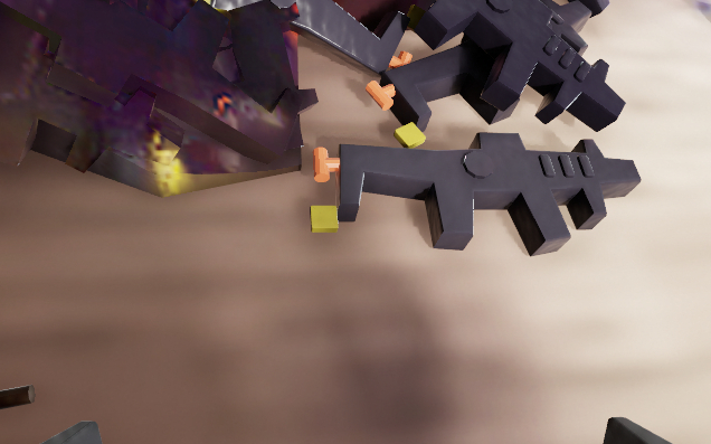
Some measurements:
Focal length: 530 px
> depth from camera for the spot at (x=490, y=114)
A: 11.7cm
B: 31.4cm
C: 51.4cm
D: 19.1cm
D
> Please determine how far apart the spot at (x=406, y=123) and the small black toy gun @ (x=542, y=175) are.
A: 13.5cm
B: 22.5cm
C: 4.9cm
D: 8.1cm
C
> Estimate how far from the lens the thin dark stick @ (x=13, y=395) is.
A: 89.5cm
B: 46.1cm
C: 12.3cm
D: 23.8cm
C
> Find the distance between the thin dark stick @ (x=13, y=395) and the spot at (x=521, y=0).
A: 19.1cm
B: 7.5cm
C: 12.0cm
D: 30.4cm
A
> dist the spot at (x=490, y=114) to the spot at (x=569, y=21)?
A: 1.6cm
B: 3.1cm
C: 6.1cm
C
